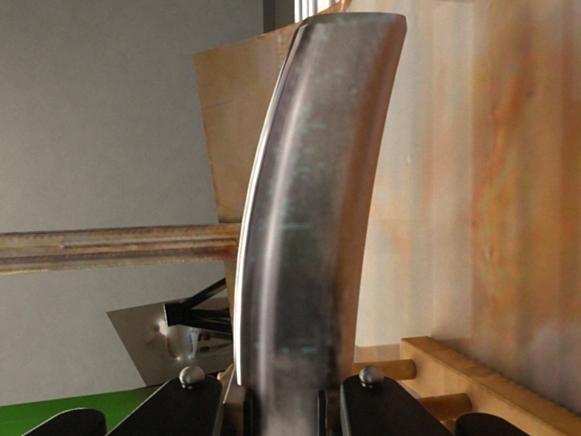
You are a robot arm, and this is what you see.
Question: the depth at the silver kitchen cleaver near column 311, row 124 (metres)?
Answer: approx. 0.11 metres

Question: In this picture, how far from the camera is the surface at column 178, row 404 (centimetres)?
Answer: approx. 10 centimetres

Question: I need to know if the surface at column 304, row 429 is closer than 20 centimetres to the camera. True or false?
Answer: true

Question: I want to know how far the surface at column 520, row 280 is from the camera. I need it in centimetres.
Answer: approx. 20 centimetres

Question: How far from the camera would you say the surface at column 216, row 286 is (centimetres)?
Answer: approx. 179 centimetres

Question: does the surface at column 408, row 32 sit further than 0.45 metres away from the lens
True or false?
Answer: false

